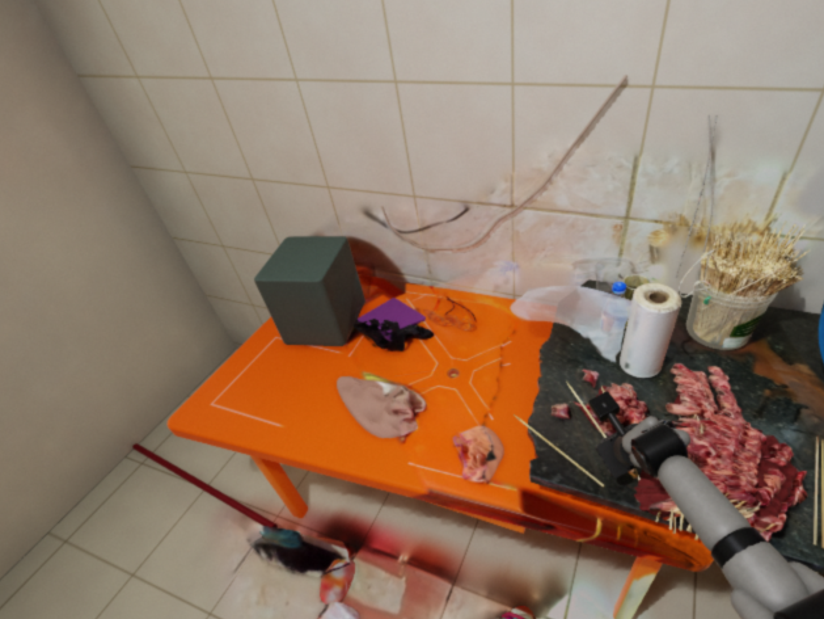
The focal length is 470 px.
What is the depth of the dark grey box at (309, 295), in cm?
140.6
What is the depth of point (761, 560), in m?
0.532
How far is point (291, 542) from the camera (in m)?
1.605
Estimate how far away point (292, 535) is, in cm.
158.5
